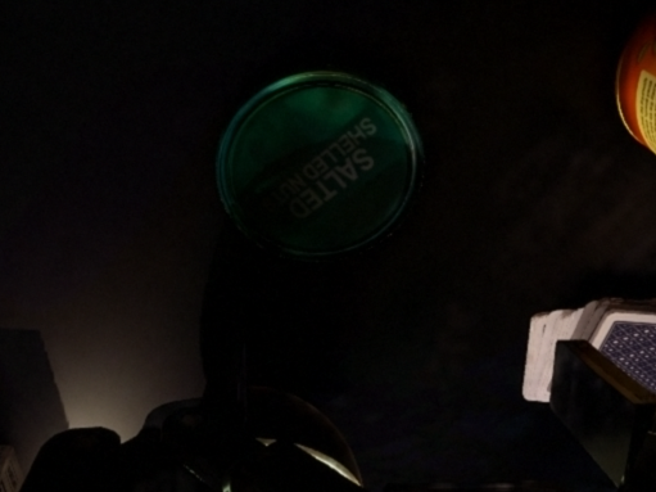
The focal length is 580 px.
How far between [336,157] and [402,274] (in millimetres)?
73

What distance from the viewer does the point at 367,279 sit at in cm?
28.2

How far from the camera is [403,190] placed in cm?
25.1

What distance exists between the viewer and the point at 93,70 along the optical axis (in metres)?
0.219

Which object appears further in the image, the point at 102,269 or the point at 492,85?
the point at 102,269

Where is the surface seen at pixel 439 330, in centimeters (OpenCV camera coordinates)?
(5.8, 4.5, 30.3)

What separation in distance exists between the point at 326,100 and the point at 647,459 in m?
0.169

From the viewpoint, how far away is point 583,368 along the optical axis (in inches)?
5.73

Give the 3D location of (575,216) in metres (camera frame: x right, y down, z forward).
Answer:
(0.112, -0.013, 0.270)

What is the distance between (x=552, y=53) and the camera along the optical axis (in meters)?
0.229

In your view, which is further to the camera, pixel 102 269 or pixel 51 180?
pixel 102 269

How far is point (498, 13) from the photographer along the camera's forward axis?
219 millimetres

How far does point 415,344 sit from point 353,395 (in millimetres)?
49

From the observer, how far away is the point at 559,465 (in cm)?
37.5

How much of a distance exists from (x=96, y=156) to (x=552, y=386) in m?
0.191

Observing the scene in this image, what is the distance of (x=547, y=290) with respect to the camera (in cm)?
29.3
